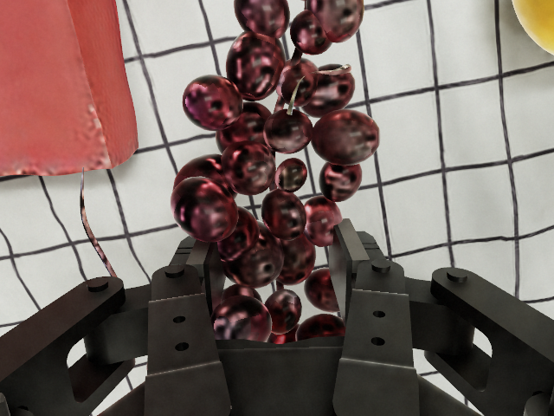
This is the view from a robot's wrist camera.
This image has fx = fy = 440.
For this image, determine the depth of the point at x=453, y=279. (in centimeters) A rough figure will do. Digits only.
11
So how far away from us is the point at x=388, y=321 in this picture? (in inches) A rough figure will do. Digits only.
3
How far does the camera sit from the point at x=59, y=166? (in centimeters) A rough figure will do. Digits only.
20
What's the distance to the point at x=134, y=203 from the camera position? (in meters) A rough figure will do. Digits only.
0.26
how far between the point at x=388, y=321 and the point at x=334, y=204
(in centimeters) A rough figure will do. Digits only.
7
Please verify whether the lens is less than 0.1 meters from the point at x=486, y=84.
no
